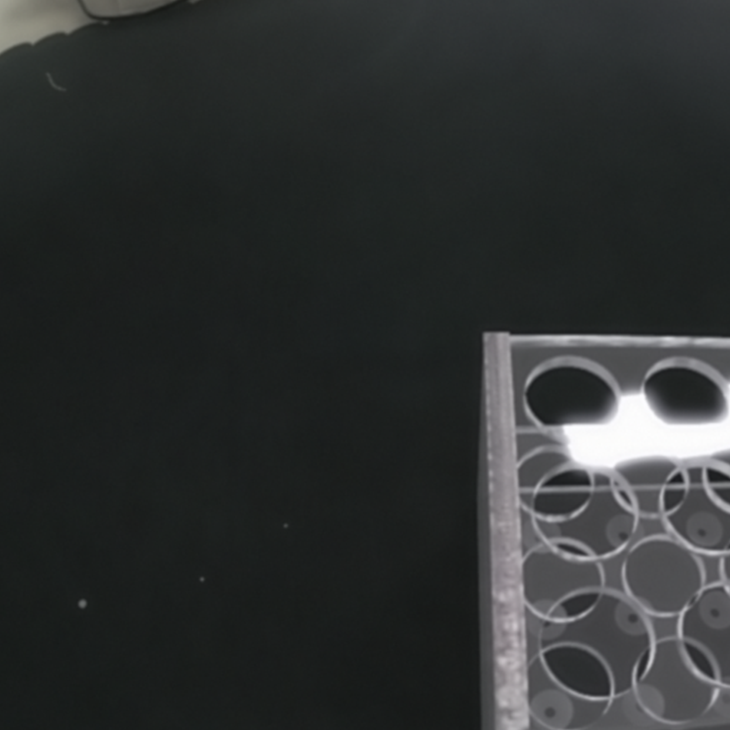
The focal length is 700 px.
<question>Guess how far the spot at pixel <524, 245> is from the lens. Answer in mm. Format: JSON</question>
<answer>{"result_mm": 263}</answer>
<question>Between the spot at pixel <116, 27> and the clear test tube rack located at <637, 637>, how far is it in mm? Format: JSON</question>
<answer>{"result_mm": 519}</answer>
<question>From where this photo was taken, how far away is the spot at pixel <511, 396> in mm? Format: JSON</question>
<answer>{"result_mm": 131}</answer>
